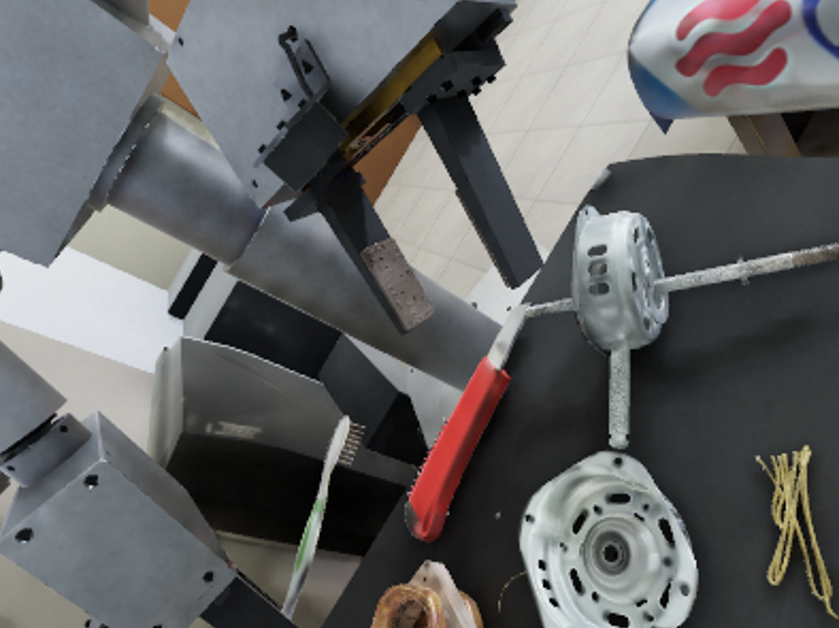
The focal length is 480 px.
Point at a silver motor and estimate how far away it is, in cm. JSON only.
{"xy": [612, 307], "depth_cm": 24.8}
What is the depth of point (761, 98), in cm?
44.8
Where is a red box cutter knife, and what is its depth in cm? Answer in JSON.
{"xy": [424, 511], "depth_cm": 35.6}
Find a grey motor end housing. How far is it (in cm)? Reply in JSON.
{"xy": [635, 539], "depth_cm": 24.1}
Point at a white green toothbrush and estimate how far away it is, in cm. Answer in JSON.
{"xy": [314, 529], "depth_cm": 32.1}
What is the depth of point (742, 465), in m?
0.23
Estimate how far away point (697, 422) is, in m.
0.25
